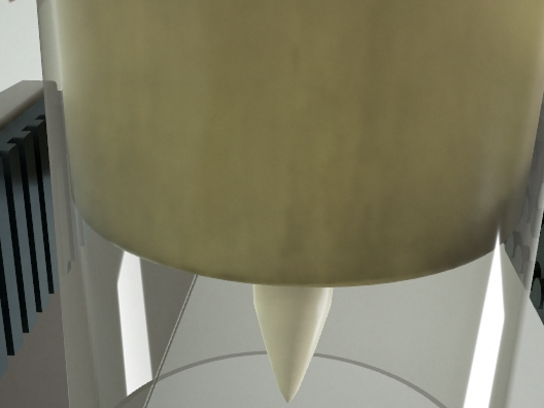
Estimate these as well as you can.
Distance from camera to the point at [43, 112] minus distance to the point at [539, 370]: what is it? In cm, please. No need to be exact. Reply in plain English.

Something like -143cm.

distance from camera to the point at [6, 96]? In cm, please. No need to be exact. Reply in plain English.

The camera is 9cm from the point at [6, 96].

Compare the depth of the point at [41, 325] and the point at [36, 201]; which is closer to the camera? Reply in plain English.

Should be the point at [36, 201].

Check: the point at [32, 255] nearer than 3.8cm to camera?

No

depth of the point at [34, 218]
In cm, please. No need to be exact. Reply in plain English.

The camera is 8cm from the point at [34, 218].

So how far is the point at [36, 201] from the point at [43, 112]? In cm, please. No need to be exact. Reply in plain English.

It's about 1cm.

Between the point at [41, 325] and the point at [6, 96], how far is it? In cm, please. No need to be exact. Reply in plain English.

Around 93cm.

